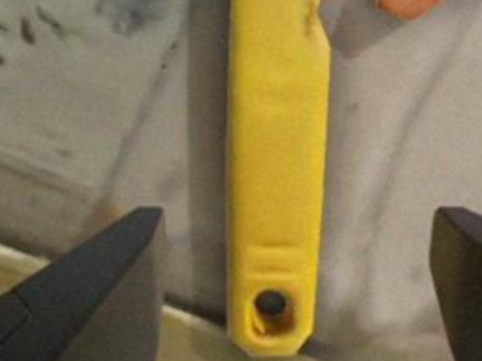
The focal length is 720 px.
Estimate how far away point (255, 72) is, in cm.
15.7
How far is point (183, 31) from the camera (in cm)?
16.6
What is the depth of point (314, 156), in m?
0.17
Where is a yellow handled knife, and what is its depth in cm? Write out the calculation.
Location: (295, 121)
Edges: (227, 85), (327, 90)
Span in pixels = √((327 − 227)² + (90 − 85)²) = 100 px
True span ≈ 2.2 cm
Distance from the camera = focal length × true span ÷ span in pixels = 720 × 2.2 ÷ 100 = 15.8 cm
